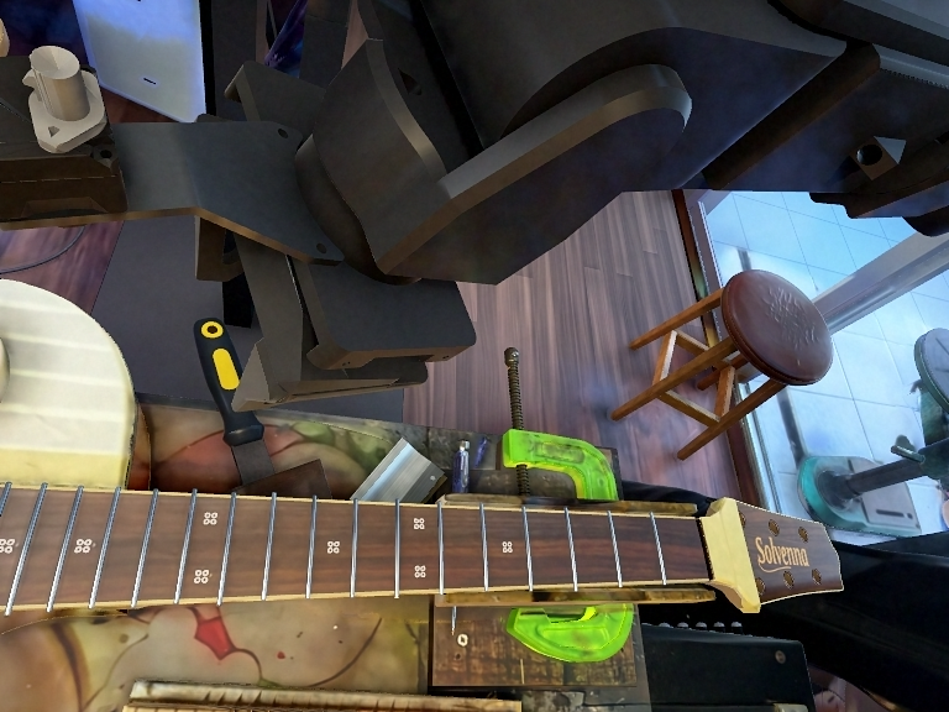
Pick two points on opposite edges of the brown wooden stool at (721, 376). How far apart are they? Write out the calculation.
True span ≈ 32.7 cm
Edges: (683, 310), (745, 416)
Span in the image = √((745 - 683)² + (416 - 310)²) = 123 px
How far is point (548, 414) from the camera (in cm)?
161.3
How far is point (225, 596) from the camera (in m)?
0.285
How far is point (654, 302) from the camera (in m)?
1.967
